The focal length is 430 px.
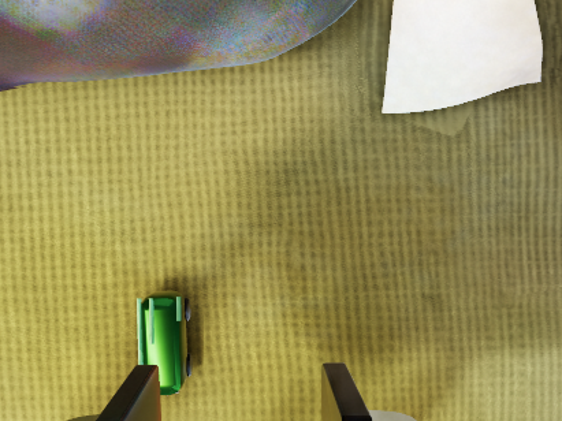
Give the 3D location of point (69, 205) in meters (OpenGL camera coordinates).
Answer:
(-0.132, 0.003, -0.261)

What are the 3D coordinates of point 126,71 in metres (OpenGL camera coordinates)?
(-0.092, 0.083, -0.256)

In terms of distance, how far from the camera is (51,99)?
0.860 ft

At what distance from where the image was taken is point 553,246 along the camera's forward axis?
0.914 ft

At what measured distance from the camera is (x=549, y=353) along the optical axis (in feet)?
0.907

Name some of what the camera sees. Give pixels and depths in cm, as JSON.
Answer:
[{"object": "green toy", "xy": [163, 351], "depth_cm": 23.5}, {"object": "white cloth", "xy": [446, 44], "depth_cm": 26.9}]

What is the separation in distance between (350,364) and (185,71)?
0.689 feet

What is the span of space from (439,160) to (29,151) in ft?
0.837

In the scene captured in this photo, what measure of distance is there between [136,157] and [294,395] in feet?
0.588

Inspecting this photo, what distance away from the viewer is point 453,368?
272mm

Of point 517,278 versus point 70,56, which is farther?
point 517,278

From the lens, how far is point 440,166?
277 mm

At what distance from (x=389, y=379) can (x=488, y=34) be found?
218mm

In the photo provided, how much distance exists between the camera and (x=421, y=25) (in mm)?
268

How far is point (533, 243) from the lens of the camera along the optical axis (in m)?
0.278

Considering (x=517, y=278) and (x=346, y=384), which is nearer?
(x=346, y=384)

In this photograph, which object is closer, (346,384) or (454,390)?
(346,384)

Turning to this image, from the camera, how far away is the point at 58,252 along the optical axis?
0.849ft
